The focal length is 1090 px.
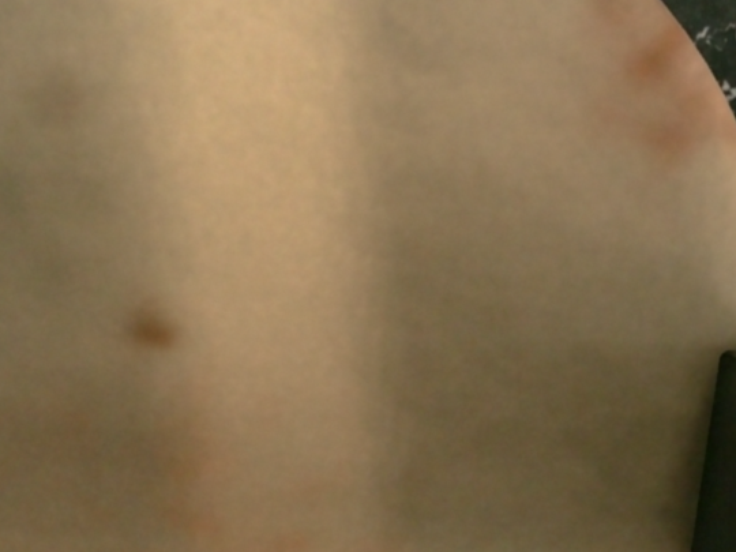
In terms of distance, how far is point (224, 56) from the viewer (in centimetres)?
7.3

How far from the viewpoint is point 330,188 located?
78mm

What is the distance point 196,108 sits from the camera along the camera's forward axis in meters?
0.075

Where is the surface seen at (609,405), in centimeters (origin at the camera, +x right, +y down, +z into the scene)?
(1.9, 1.0, 8.6)

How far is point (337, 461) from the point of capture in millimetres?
88

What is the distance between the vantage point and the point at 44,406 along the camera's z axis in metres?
0.085

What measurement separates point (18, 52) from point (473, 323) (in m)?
0.038

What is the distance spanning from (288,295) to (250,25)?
0.020 m

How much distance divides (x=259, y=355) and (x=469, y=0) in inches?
1.21

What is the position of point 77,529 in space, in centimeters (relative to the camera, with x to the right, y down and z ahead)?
(-2.4, 2.1, 9.1)

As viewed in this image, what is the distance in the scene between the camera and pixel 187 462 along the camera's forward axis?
88 mm

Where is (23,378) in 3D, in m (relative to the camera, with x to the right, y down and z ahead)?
(-0.027, 0.008, 0.084)

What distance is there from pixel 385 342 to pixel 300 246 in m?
0.010

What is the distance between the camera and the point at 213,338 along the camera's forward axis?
83 millimetres

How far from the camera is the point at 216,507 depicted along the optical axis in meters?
0.090

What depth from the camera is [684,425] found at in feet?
0.287

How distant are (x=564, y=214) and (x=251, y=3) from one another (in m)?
0.027
